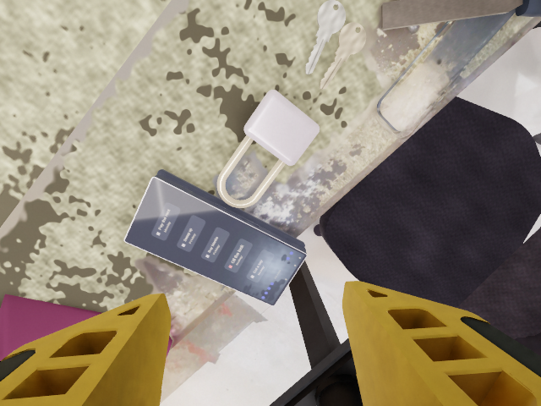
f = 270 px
Q: How far is pixel 334,339 from me, looking through this camera? [metres] Reply in plain English.
A: The estimated depth of pixel 334,339 from the camera is 0.441 metres.
Q: Relative to the silver key at 332,19, how far back does the smartphone at 254,272 sit? [metres] Reply in plain English.
A: The depth gap between the silver key at 332,19 and the farther smartphone at 254,272 is 0.050 metres.
Q: Depth of the rounded rectangular slab at 463,41 from the viewer? [metres] Reply in plain English.
A: The depth at the rounded rectangular slab at 463,41 is 0.245 metres.
